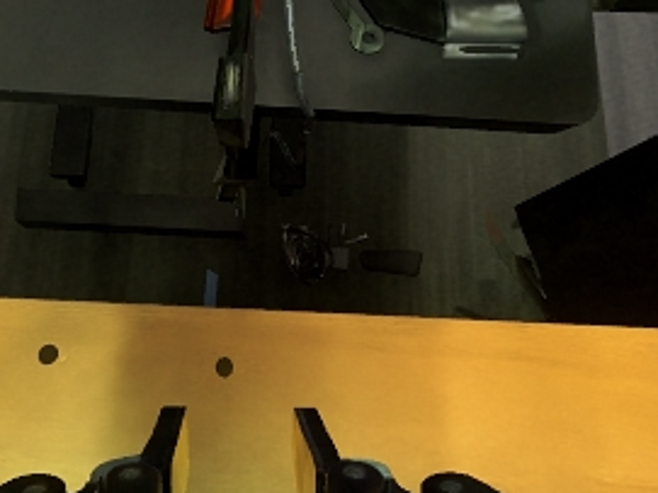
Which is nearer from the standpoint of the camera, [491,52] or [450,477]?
[450,477]

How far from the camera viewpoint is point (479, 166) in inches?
48.18

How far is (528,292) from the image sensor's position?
1148 millimetres

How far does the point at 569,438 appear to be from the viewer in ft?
0.90

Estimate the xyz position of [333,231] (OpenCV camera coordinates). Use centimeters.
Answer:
(0.3, -3.2, 115.9)

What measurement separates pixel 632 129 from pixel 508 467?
3.928 feet

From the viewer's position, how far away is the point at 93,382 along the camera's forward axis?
0.25 metres

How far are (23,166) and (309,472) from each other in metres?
1.16

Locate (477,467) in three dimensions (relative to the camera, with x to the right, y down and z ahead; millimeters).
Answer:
(60, 93, 268)

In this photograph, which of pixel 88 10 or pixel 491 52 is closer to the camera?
pixel 88 10

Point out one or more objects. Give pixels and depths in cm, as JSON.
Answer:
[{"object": "spanner", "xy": [348, 18], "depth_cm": 31.2}]

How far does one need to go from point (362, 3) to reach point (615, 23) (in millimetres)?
1223

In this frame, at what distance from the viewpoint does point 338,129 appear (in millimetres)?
1195

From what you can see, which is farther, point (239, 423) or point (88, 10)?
point (88, 10)

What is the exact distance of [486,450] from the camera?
0.27m

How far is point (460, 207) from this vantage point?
1.20 m

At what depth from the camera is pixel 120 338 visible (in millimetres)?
254

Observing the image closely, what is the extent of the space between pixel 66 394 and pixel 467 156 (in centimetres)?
108.4
